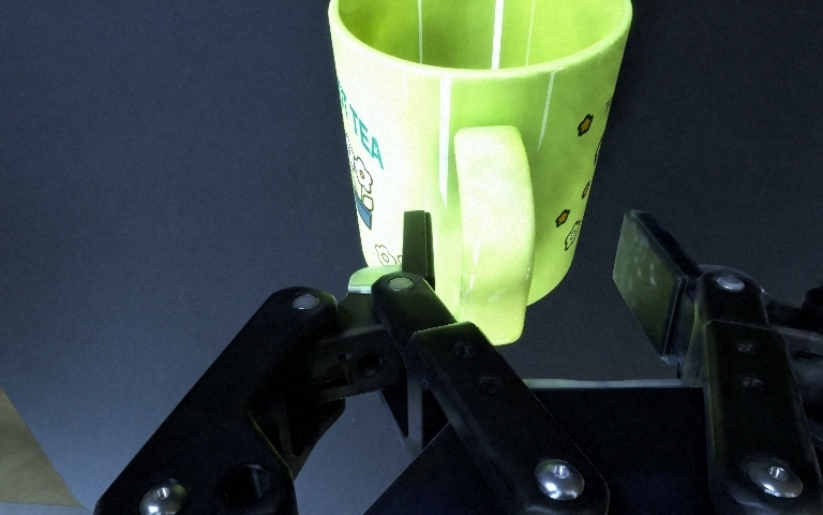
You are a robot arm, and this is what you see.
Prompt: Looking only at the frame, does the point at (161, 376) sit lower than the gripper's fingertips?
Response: Yes.

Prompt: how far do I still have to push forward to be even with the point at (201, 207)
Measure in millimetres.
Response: 113 mm.

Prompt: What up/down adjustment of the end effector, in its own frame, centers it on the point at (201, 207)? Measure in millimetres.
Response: 39 mm down.

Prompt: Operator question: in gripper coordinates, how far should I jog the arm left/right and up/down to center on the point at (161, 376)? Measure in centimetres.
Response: 18.8 cm to the left; 17.1 cm down.

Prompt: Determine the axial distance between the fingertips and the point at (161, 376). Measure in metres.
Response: 0.154 m.

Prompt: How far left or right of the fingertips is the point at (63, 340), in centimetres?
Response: 23.5 cm to the left.

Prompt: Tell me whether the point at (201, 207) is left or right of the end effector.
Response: Left.

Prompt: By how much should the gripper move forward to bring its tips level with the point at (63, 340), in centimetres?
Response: 14.3 cm.

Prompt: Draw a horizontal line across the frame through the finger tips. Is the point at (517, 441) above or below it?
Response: Below.

